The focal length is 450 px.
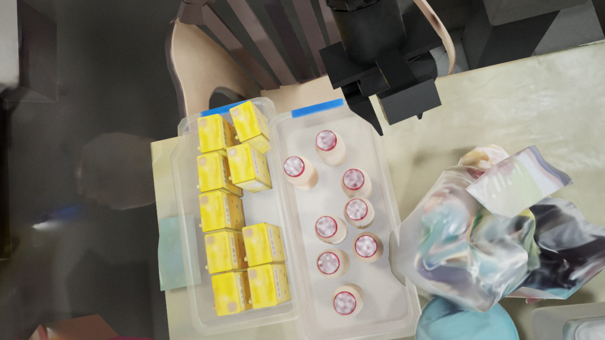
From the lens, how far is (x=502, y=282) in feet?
1.378

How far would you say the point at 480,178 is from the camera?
385 mm

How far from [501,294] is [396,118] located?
0.688 ft

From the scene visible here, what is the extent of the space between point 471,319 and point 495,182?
18.7 centimetres

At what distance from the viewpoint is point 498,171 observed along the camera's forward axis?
38.4cm

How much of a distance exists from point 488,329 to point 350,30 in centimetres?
34.5

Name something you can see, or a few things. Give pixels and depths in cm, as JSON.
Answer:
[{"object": "yellow drink carton", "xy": [240, 159], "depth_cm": 57.1}, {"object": "small drink bottle", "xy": [307, 179], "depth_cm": 57.6}]

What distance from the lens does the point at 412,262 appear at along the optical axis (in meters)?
0.453

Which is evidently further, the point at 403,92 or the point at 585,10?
the point at 585,10

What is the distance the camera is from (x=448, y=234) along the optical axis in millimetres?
426

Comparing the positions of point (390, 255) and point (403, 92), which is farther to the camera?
point (390, 255)

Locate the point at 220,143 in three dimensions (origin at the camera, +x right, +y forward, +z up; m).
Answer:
(-0.106, 0.581, 0.034)

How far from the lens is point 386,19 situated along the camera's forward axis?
0.377 meters

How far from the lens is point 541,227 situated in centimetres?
44.1

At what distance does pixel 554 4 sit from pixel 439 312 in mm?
579

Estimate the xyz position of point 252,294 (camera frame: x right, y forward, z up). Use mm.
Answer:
(-59, 535, -147)

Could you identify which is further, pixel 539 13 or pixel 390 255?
pixel 539 13

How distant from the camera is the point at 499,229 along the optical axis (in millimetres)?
431
